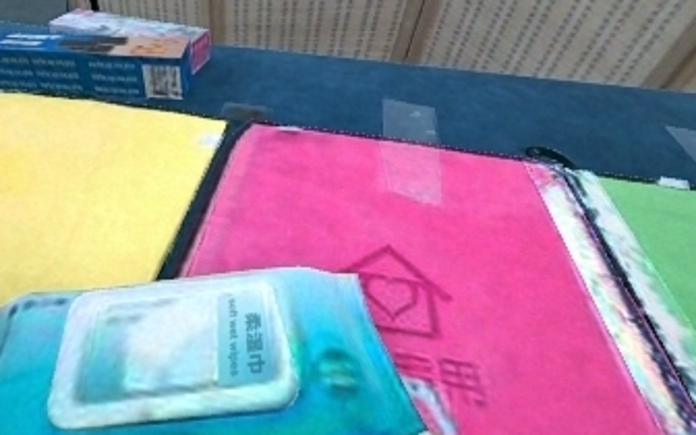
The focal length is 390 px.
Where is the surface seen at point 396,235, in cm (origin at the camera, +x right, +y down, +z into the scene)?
(2.6, 1.6, 31.3)

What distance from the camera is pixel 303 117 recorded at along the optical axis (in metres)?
0.424

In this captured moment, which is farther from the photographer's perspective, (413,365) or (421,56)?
(421,56)

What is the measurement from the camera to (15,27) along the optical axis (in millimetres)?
478

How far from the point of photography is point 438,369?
9.27 inches

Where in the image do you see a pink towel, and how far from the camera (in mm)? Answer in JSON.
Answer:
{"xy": [460, 324], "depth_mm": 264}

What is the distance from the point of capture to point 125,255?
0.236m

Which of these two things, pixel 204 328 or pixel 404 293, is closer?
pixel 204 328

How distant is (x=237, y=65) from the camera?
49.3 centimetres

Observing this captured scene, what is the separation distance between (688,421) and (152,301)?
279mm

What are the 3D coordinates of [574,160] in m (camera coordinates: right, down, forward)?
(0.187, -0.046, 0.447)

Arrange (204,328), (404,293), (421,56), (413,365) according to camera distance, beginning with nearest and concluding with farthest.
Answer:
(204,328) < (413,365) < (404,293) < (421,56)

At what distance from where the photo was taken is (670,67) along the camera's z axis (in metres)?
1.091

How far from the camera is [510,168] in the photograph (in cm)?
41.1

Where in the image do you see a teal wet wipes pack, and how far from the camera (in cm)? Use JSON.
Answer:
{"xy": [94, 371], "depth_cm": 13.4}

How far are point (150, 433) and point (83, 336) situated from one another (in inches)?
2.08

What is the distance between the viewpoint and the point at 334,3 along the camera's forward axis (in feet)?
2.998

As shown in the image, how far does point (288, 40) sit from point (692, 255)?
2.863 feet

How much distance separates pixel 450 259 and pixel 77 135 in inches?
13.33
